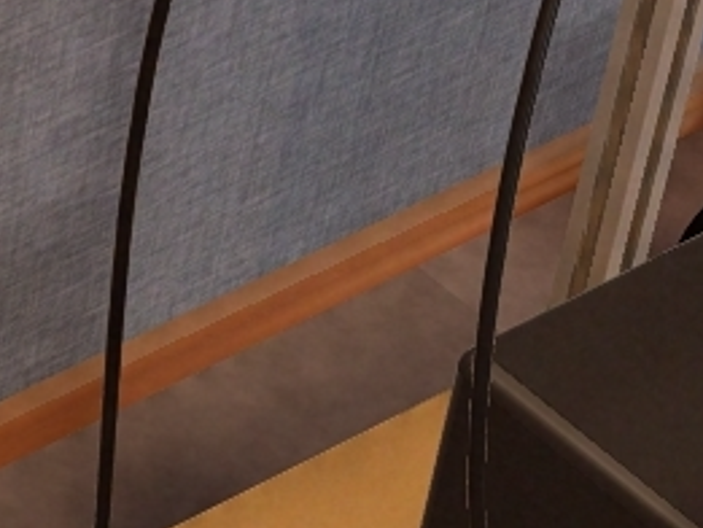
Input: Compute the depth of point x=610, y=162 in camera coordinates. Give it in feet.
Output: 5.5ft
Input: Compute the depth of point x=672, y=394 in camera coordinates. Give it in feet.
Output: 4.1ft
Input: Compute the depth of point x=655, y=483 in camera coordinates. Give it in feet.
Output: 4.0ft
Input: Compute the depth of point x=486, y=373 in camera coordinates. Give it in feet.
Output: 3.8ft
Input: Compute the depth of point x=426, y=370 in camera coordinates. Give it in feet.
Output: 6.3ft
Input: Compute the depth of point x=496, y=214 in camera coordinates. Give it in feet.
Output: 3.7ft
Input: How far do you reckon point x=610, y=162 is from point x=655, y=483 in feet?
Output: 1.5ft
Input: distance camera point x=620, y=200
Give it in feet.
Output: 5.5ft
